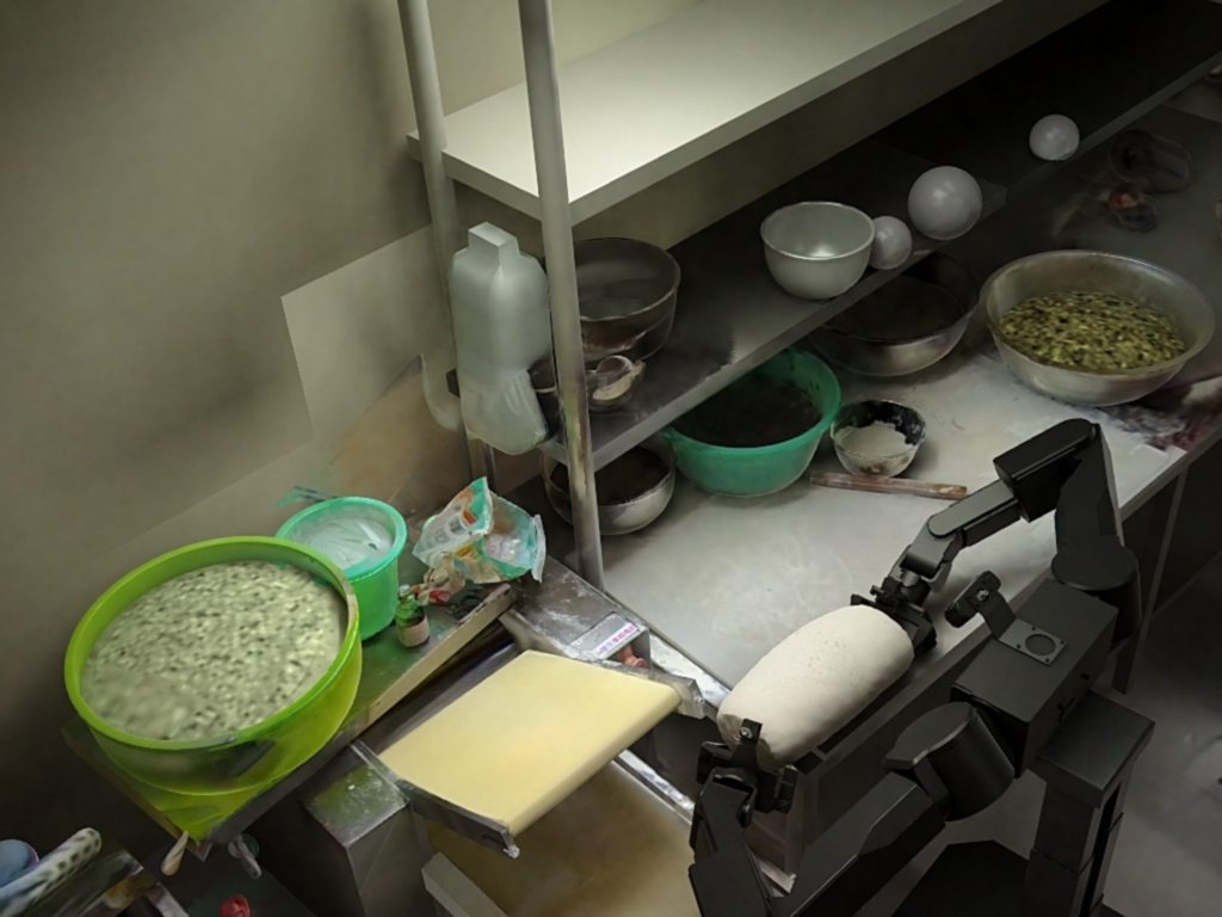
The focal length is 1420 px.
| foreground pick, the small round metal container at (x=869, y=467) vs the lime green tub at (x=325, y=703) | lime green tub |
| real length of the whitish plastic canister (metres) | 0.4 |
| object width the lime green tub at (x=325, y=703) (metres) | 0.4 |
